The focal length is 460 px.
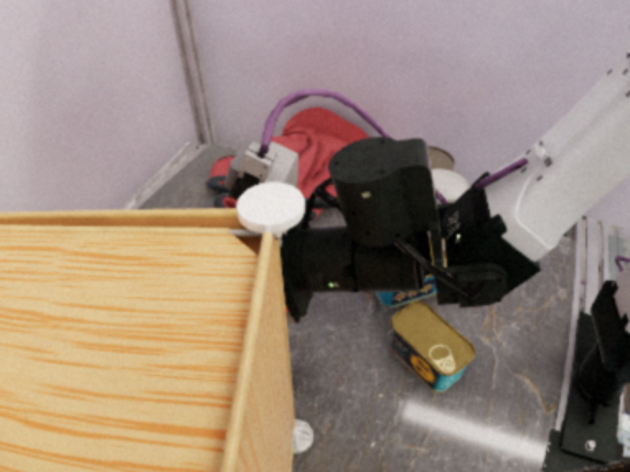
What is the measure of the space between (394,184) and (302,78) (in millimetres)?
535

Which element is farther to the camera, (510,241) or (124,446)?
(510,241)

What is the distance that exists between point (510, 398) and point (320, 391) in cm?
22.1

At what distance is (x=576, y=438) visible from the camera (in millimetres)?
422

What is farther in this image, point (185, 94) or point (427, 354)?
point (185, 94)

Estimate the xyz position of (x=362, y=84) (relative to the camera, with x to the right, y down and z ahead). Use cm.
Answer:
(8.2, -24.9, 73.8)

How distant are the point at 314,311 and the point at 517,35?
47.6 cm

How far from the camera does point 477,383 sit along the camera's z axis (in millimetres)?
497

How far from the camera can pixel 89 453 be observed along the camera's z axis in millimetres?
154

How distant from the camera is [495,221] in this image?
1.012ft

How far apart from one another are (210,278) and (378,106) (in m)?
0.598

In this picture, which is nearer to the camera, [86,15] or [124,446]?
[124,446]

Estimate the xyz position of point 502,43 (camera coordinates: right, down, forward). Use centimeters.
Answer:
(27.7, -27.1, 59.1)

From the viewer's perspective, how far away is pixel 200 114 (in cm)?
88.9

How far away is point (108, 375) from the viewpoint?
0.599ft

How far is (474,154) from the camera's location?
0.729 meters

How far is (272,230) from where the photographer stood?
0.240 meters

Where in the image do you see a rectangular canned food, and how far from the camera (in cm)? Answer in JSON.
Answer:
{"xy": [418, 322], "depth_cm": 50.8}
